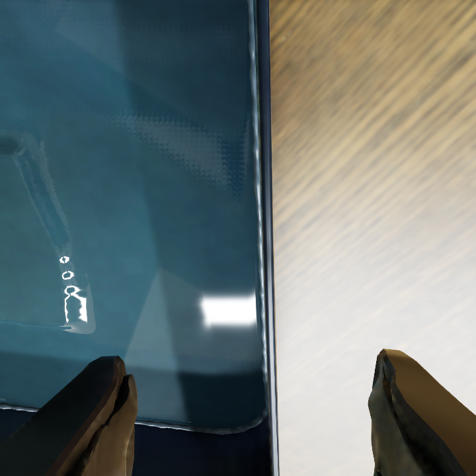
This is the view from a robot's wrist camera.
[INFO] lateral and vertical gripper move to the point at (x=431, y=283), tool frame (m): right by 0.045 and down by 0.029
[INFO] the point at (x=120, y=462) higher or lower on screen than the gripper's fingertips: lower
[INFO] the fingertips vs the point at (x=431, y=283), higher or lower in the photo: lower
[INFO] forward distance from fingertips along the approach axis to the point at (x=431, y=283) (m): 0.069
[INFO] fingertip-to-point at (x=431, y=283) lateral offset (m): right by 0.045
